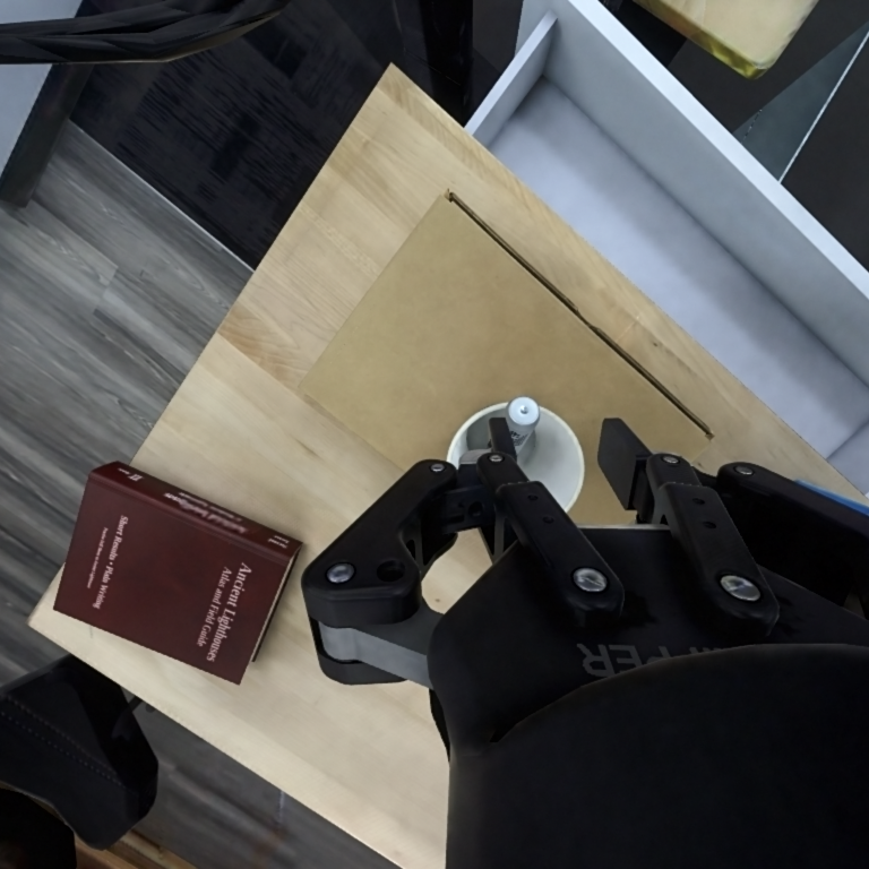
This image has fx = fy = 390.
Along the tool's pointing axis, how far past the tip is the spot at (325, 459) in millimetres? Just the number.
246
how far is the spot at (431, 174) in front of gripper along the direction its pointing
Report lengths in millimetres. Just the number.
308
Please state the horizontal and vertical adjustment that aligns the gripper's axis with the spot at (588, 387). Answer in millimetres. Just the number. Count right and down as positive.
[70, 33]
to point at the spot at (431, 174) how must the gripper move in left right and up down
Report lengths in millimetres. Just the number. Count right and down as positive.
[-79, -149]
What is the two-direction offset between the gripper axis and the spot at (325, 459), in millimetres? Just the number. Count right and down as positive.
[-204, 145]
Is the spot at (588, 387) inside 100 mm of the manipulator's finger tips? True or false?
false
